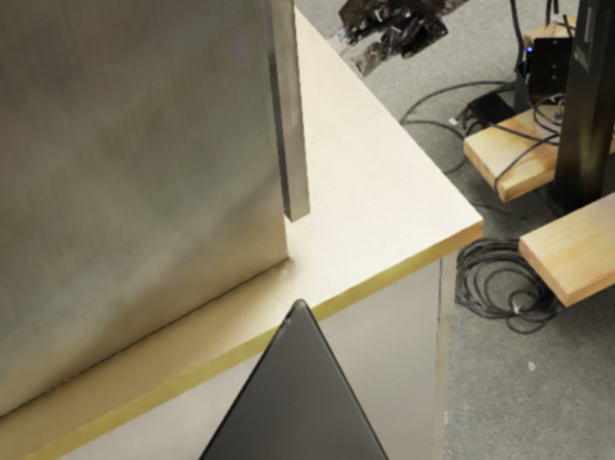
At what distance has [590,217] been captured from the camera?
7.305ft

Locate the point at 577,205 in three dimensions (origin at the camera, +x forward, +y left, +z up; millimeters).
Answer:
(2267, -464, 42)

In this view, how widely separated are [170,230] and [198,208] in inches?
1.16

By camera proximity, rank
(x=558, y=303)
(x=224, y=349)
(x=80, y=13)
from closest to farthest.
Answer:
1. (x=80, y=13)
2. (x=224, y=349)
3. (x=558, y=303)

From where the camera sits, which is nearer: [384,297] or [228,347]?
[228,347]

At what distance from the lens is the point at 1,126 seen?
0.92 m

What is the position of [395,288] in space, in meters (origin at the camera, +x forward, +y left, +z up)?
(1.272, -0.084, -0.057)

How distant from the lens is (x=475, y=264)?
2.32m

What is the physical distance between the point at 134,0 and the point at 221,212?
26.0cm

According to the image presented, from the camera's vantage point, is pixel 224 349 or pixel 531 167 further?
pixel 531 167

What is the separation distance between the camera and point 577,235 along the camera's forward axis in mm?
2204

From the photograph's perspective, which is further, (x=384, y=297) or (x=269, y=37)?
(x=384, y=297)

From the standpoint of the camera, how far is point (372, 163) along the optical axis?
129.5 centimetres

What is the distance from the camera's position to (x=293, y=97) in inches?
42.39

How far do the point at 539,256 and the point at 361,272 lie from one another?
102.5 centimetres

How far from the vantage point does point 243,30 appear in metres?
0.99

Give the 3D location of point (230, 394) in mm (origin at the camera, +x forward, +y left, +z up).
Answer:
(1245, 72, -155)

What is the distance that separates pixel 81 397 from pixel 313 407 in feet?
1.65

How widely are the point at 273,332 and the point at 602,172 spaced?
3.858 ft

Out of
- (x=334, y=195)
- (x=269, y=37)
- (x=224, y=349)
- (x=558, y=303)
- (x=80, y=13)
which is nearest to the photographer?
(x=80, y=13)

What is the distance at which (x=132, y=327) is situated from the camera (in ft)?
3.81

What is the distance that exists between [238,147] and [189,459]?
14.30 inches

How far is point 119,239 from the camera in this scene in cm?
107.0
